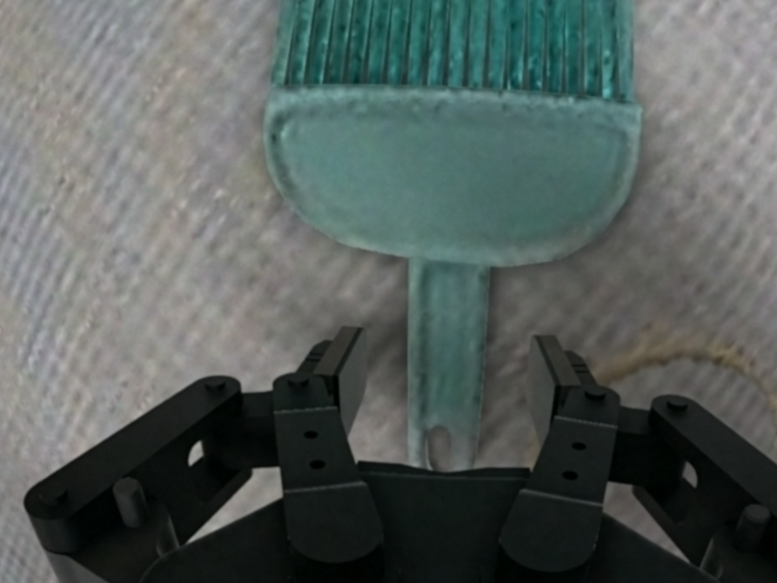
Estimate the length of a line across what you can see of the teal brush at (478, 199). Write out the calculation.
True size ≈ 10.7 cm
Endpoints: (279, 190), (621, 207)
Size in pixels = sqrt((621 - 279)^2 + (207 - 190)^2) = 342 px
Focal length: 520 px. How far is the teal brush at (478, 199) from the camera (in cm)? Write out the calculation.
Depth = focal length * true size / size in pixels = 520 * 10.7 / 342 = 16.3 cm
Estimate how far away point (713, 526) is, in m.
0.079
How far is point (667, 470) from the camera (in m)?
0.102
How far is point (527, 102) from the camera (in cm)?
15.6
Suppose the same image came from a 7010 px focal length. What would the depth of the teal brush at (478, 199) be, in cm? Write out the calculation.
Depth = focal length * true size / size in pixels = 7010 * 10.7 / 342 = 219.3 cm
